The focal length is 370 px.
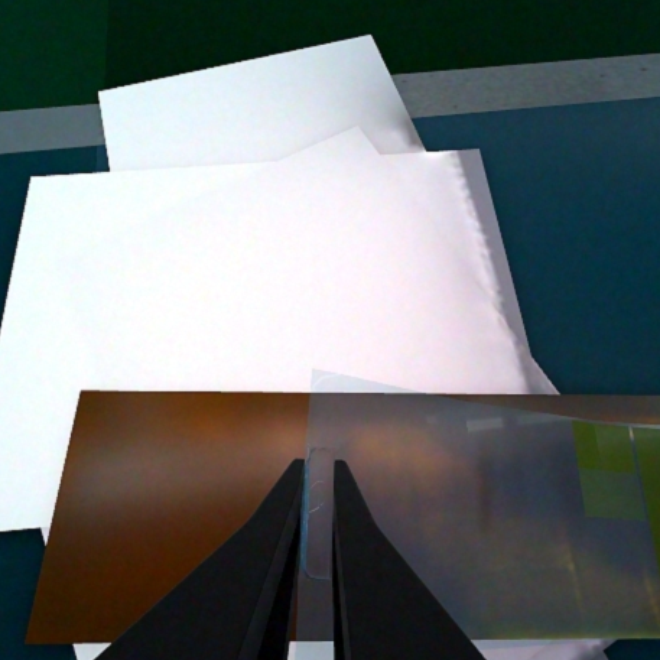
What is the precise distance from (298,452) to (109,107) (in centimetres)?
28.3

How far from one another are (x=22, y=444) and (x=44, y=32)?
1.095ft

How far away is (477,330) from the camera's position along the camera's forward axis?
0.214 metres

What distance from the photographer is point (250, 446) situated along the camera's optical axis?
0.192 metres

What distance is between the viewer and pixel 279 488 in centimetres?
8.5

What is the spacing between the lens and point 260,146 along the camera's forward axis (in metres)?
0.267

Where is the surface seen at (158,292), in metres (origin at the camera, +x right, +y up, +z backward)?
(-0.102, 0.022, -0.224)

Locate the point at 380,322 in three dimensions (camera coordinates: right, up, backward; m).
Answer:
(0.030, 0.004, -0.216)

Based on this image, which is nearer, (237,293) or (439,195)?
(237,293)

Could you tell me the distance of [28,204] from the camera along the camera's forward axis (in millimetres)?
247

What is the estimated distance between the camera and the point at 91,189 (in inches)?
9.85

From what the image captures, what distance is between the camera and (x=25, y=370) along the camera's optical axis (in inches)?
8.33

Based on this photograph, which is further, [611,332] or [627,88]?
[627,88]

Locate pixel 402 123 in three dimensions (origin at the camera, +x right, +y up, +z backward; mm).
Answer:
(53, 150, -272)

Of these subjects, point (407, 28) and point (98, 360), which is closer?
point (98, 360)

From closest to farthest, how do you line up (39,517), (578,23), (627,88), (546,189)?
(39,517)
(546,189)
(627,88)
(578,23)

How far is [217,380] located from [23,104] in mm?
274

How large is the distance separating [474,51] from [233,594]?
15.33 inches

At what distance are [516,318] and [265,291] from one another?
0.150m

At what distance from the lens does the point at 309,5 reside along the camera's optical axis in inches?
12.76

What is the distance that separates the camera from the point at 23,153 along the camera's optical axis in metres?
0.269

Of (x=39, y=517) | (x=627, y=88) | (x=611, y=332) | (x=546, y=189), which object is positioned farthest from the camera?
(x=627, y=88)

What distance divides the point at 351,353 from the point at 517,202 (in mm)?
158
